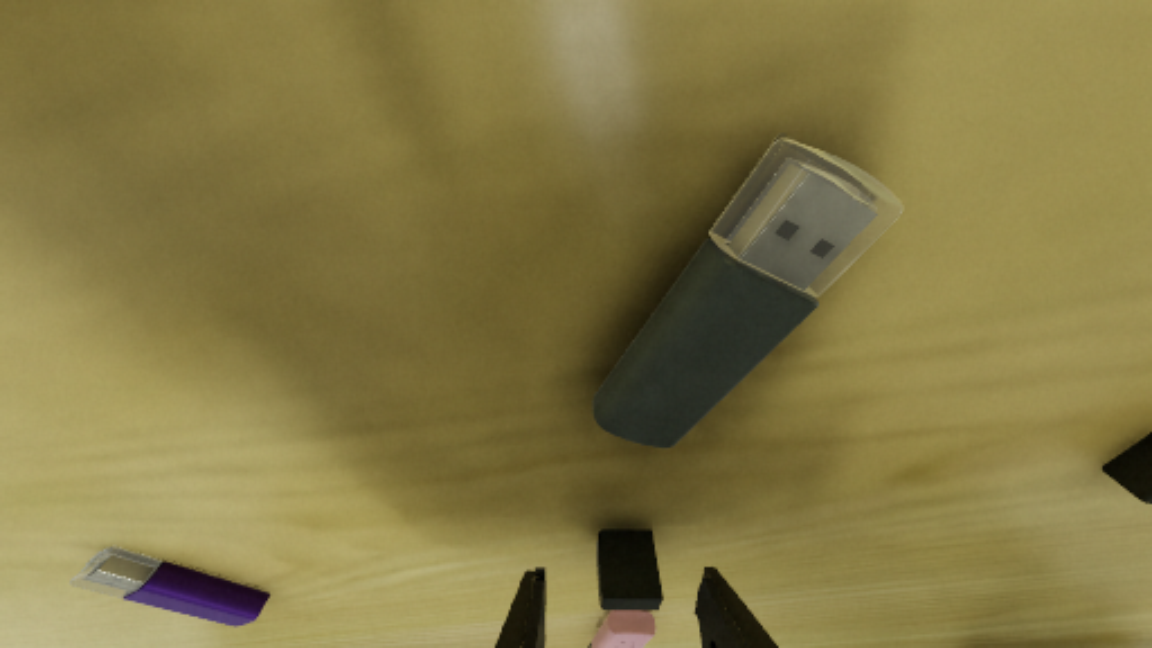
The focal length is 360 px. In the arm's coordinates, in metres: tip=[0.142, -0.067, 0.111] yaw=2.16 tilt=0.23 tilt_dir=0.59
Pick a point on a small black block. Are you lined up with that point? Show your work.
Small black block: pixel (619, 561)
Spot straight below the gripper: (615, 525)
Gap right in the picture ≈ 0.000 m
Gap up in the picture ≈ 0.000 m
Picture right, in the arm's axes = (cos(yaw), sin(yaw)) = (cos(2.16), sin(2.16)) = (-0.556, 0.831)
Picture up, in the arm's axes = (-sin(yaw), cos(yaw)) = (-0.831, -0.556)
Move = gap right * picture right + gap up * picture up = 0.000 * (-0.556, 0.831) + 0.000 * (-0.831, -0.556) = (0.000, 0.000) m
Target = tip + move = (0.142, -0.067) + (0.000, 0.000) = (0.142, -0.067) m
Distance to move = sqrt(0.000^2 + 0.000^2) = 0.000 m
Lined up (within 0.02 m)? 0.000 < 0.02, so yes
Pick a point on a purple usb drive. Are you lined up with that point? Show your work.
Purple usb drive: pixel (244, 601)
Spot straight below the gripper: (615, 525)
Gap right in the picture ≈ -0.133 m
Gap up in the picture ≈ -0.047 m
Picture right, in the arm's axes = (cos(yaw), sin(yaw)) = (cos(2.16), sin(2.16)) = (-0.556, 0.831)
Picture up, in the arm's axes = (-sin(yaw), cos(yaw)) = (-0.831, -0.556)
Move = gap right * picture right + gap up * picture up = -0.133 * (-0.556, 0.831) + (-0.047) * (-0.831, -0.556) = (0.113, -0.084) m
Target = tip + move = (0.142, -0.067) + (0.113, -0.084) = (0.255, -0.151) m
Distance to move = sqrt(0.113^2 + (-0.084)^2) = 0.141 m
Lined up (within 0.02 m)? 0.141 >= 0.02, so no
